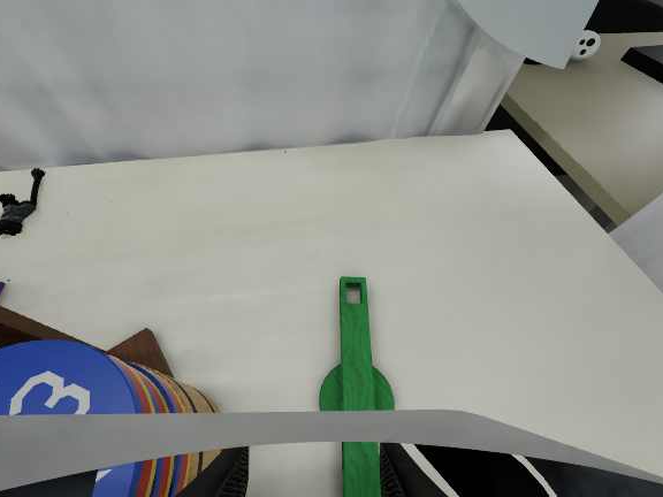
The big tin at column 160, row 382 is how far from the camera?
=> 7 inches
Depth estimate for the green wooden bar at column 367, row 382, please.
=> 11 inches
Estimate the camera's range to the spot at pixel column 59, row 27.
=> 12 inches
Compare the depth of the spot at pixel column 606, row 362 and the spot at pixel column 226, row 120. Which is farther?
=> the spot at pixel column 226, row 120
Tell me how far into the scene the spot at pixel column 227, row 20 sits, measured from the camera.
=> 13 inches
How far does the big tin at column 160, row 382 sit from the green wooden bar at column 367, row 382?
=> 7 inches
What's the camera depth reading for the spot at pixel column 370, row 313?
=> 13 inches
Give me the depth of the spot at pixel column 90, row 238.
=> 14 inches
